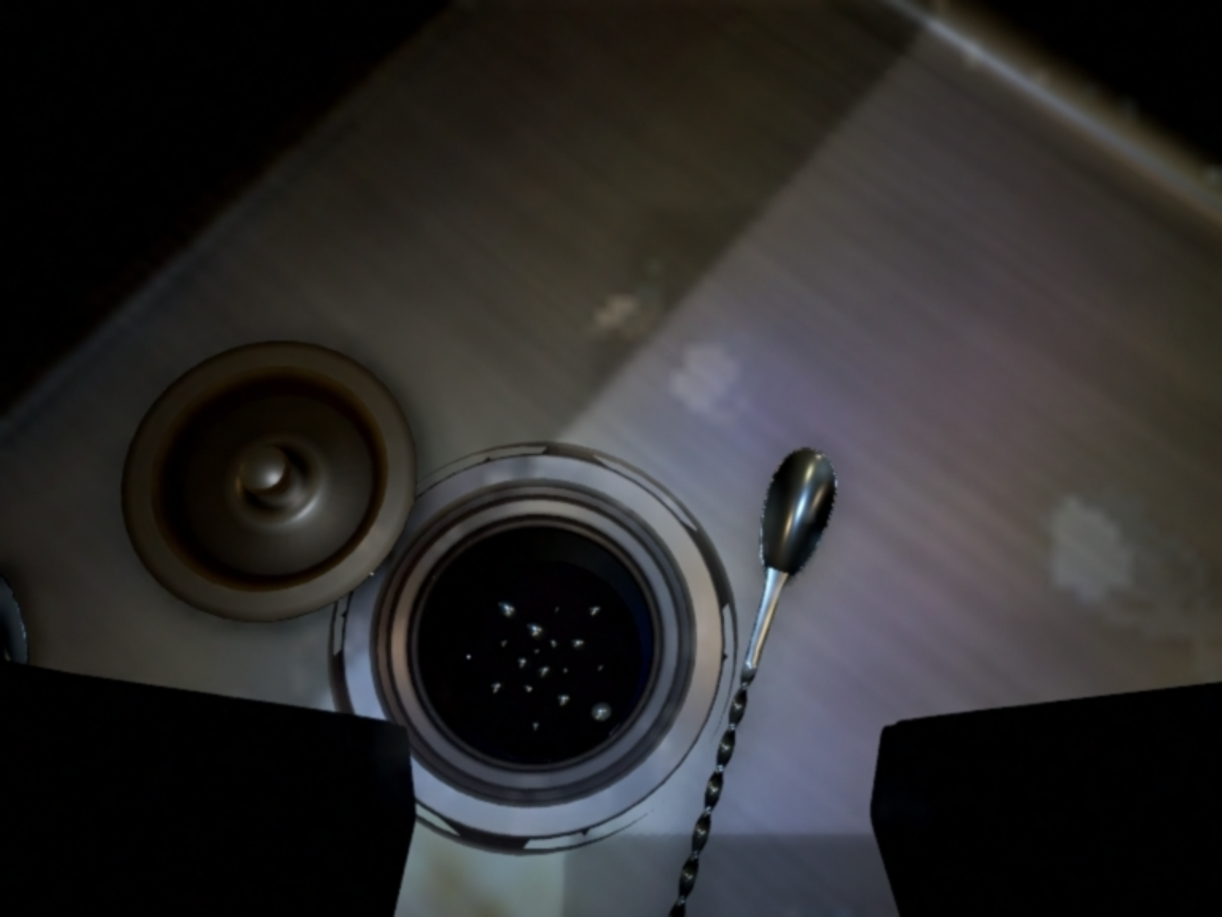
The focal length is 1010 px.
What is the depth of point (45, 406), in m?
0.302
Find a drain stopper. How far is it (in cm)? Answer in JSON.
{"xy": [268, 505], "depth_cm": 28.9}
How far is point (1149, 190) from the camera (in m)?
0.328
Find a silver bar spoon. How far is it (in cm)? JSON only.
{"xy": [793, 543], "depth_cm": 29.2}
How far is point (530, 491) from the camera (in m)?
0.301
